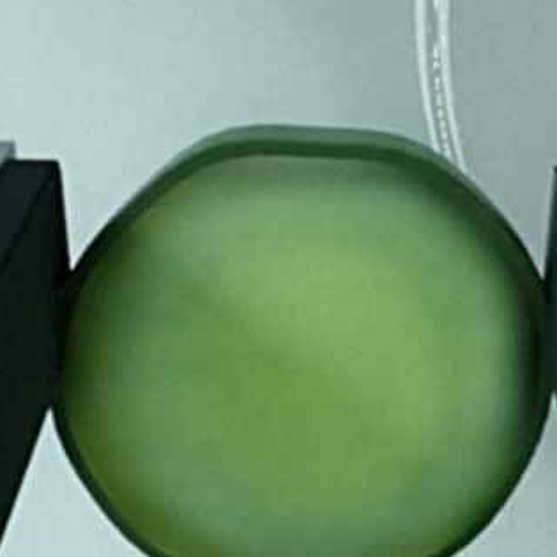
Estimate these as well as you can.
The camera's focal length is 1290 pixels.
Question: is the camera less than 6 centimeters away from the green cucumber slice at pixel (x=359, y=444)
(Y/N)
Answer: N

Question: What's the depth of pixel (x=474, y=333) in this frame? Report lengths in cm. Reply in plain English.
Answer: The distance from the camera to pixel (x=474, y=333) is 7.9 centimeters.

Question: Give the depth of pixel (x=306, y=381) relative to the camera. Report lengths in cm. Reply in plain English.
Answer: Pixel (x=306, y=381) is at a depth of 8.0 centimeters.

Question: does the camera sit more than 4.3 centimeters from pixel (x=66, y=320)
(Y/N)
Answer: Y

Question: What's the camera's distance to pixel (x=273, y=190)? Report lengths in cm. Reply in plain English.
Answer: Pixel (x=273, y=190) has a depth from the camera of 7.7 centimeters.

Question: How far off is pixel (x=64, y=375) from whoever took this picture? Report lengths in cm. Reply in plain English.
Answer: The range from the camera to pixel (x=64, y=375) is 8.0 centimeters.

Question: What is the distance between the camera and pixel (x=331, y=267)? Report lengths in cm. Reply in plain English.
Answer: The z-distance from the camera to pixel (x=331, y=267) is 7.8 centimeters.

